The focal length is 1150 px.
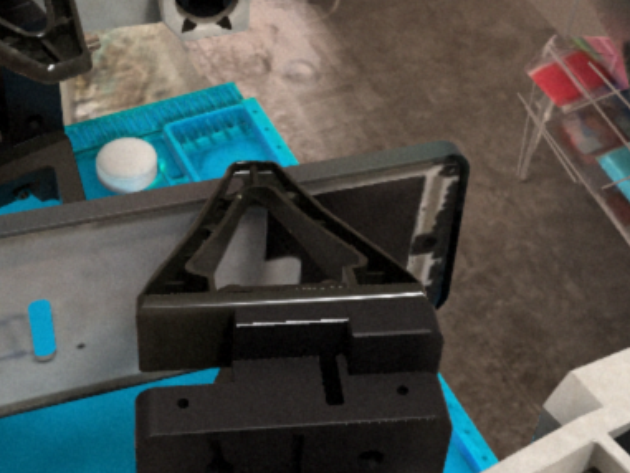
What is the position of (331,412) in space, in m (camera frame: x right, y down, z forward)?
(0.003, 0.035, 0.231)

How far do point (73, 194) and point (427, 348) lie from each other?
0.183 meters

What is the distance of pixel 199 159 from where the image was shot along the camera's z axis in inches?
25.16

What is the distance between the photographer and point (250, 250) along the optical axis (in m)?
0.322

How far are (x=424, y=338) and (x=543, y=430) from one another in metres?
0.070

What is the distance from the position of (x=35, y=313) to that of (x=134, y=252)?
0.889ft

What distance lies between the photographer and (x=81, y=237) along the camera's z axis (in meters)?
0.295

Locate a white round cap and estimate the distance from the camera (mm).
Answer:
(124, 164), 615 mm

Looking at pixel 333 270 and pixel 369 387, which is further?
pixel 333 270

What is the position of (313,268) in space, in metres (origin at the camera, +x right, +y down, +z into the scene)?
(0.000, 0.009, 0.337)

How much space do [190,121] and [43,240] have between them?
0.363 meters

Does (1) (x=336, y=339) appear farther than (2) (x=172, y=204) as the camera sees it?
No

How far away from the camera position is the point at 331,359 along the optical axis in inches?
9.80

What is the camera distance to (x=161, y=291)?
25.7 cm

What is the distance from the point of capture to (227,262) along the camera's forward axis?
0.322 m

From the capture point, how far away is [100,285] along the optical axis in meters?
0.309

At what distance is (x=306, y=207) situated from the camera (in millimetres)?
296

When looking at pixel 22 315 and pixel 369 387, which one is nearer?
pixel 369 387
